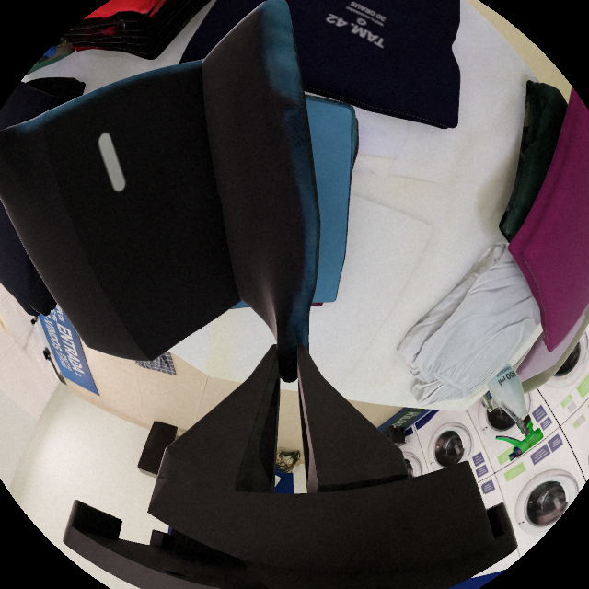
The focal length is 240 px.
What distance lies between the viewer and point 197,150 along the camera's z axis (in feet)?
0.41

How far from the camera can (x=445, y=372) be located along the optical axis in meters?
0.29

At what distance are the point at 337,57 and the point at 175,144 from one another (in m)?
0.14

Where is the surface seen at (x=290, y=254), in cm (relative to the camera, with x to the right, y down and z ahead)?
(-0.2, -1.7, 10.0)

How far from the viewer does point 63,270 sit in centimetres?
11.6

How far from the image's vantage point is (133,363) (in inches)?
60.96

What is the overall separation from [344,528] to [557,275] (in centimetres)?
34.9

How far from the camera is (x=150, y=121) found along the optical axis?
3.80 inches

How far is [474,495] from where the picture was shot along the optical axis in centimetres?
2.6

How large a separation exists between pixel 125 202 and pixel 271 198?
0.10 metres

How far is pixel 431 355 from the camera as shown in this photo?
0.28 metres

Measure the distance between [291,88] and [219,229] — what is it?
0.12 meters

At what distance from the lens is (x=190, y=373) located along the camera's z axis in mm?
1591

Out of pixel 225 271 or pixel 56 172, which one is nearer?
pixel 56 172

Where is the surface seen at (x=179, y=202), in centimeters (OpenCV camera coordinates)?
(-7.5, -6.0, 13.5)

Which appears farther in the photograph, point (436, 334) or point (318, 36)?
point (436, 334)

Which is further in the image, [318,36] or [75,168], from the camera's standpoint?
[318,36]
